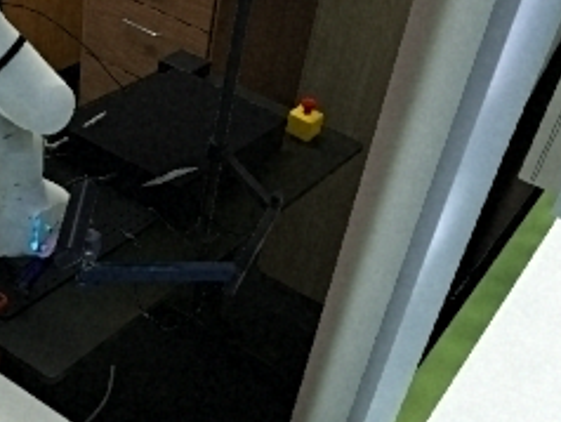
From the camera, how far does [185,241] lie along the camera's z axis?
1.753 metres

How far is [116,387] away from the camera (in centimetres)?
251.7

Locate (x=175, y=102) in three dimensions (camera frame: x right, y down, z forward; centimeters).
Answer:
(-26.3, -26.9, 209.0)

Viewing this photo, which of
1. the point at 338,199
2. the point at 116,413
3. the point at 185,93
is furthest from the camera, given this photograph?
the point at 338,199

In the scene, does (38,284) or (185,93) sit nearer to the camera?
(38,284)

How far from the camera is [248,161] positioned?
2.040m

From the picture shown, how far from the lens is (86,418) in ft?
7.873

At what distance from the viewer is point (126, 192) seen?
1.859 meters

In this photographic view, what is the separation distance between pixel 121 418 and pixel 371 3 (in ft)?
4.597

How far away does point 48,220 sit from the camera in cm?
160.0

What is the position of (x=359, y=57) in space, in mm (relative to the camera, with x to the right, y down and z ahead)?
(229, -446, 2467)

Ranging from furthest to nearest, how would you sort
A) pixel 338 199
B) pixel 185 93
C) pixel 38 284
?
pixel 338 199
pixel 185 93
pixel 38 284

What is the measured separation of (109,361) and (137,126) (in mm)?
957

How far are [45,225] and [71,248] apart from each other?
479mm

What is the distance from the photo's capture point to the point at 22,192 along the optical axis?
59.60 inches

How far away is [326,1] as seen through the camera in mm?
2446

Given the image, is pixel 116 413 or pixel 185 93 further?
pixel 116 413

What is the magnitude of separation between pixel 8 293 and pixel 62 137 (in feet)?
1.569

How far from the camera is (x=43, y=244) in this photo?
160.7 centimetres

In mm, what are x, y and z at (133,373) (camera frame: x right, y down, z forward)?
(-465, 512, 2577)

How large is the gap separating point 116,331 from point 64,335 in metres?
0.095

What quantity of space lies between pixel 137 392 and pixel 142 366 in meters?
0.110
